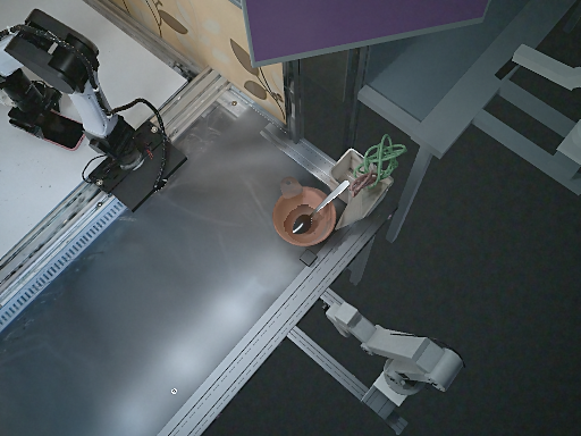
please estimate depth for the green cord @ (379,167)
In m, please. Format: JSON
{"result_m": 1.16}

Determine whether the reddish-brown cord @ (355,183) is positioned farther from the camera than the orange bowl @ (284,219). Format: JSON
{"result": false}

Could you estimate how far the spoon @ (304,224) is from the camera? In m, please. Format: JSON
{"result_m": 1.29}

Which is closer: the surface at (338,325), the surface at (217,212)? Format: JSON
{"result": "surface at (338,325)"}

